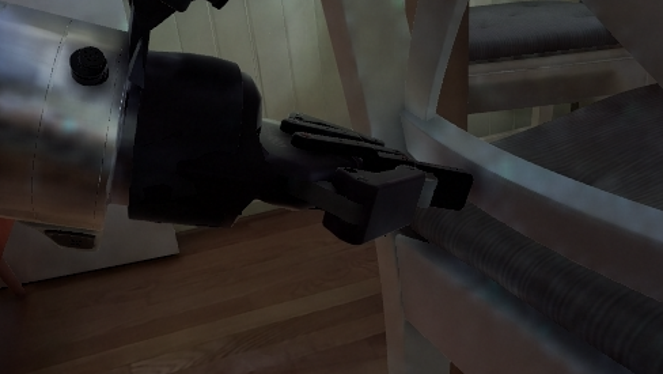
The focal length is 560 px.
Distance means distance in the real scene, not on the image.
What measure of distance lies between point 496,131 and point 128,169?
1.579m

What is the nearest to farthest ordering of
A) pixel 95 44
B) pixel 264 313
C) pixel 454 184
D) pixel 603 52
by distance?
pixel 95 44, pixel 454 184, pixel 603 52, pixel 264 313

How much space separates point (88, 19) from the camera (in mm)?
1126

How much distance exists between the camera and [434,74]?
0.311 metres

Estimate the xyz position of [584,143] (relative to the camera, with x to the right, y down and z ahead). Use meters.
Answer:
(0.198, -0.034, 0.449)

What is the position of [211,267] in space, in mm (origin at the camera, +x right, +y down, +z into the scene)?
(-275, 184, 1276)

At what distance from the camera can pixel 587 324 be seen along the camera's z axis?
275 mm

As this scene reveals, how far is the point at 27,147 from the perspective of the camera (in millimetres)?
200

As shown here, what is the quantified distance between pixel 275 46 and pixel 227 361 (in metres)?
0.760

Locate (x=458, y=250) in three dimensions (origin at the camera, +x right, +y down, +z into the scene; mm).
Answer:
(81, 41, 361)

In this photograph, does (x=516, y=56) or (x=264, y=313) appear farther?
(x=264, y=313)

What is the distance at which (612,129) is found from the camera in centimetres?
46.8

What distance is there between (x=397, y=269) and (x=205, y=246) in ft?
3.272

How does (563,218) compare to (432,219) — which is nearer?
(563,218)

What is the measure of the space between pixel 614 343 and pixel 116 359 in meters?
0.940

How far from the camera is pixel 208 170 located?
22.8cm

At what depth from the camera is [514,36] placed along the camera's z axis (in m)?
0.919

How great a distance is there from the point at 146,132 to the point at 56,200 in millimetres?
43

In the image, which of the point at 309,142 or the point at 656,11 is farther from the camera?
the point at 309,142

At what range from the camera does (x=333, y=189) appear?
0.238m

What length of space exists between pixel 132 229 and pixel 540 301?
1.132 metres

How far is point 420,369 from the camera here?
1.610ft

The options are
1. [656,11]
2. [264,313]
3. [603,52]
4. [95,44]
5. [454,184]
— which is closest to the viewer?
[656,11]
